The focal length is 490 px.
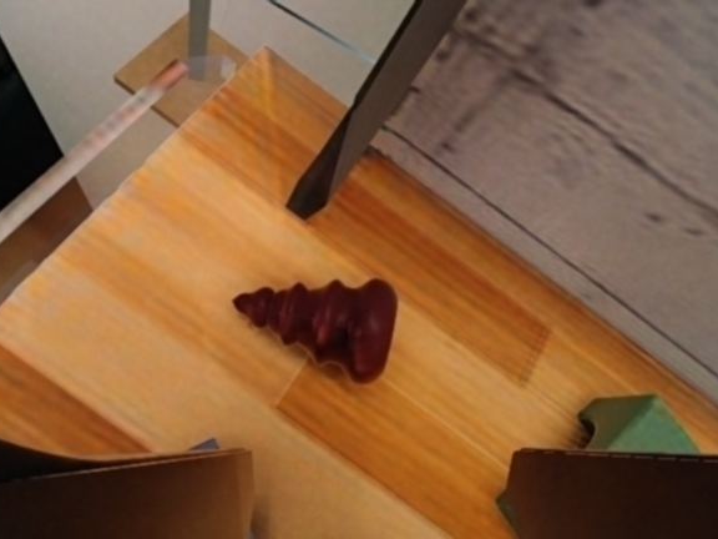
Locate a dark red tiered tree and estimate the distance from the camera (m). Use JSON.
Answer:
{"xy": [370, 318], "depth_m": 0.142}

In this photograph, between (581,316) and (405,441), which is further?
(581,316)

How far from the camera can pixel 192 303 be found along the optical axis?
15.9 centimetres

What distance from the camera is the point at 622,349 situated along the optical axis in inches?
8.33

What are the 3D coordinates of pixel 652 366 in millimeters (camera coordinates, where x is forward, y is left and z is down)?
(214, -122, 40)

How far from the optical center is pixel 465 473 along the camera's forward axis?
0.569ft

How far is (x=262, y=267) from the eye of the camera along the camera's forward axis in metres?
0.17

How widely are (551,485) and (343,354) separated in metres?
0.08

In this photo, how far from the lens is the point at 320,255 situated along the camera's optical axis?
18.0cm

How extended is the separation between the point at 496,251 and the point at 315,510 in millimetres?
121

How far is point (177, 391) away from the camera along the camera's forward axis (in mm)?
150

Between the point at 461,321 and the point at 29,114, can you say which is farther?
the point at 29,114

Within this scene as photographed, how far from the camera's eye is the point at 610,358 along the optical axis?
20.8 cm

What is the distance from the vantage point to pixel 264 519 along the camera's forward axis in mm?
148

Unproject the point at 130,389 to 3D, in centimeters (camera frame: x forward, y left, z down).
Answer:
(14.5, 7.1, 3.7)

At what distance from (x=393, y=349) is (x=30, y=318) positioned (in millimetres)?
119

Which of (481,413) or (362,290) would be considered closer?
(362,290)

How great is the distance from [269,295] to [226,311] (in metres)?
0.02
